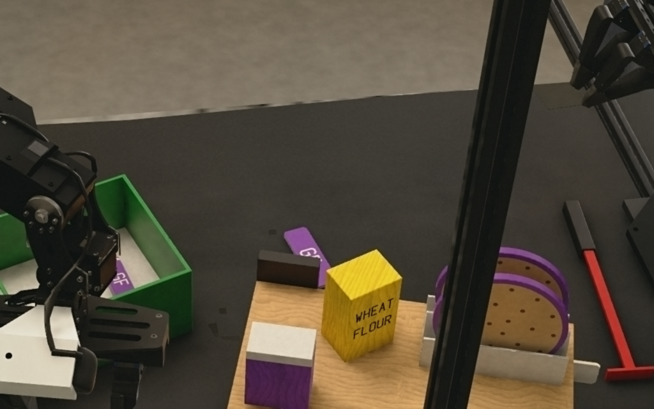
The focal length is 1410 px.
What does the flour at pixel x=347, y=311 measure lengthwise? Tell me briefly. Best guess, 9.0 cm.
How broad is the flour at pixel x=347, y=311? Tell me briefly. Best guess: 6.2 cm.
I'm trying to figure out if the red stick at pixel x=582, y=232 or the flour at pixel x=347, y=311 is closer to the camera. Which? Tell me briefly. The flour, I think.
the depth at the purple box at pixel x=269, y=362? Answer in a sentence. That's 110.3 cm.
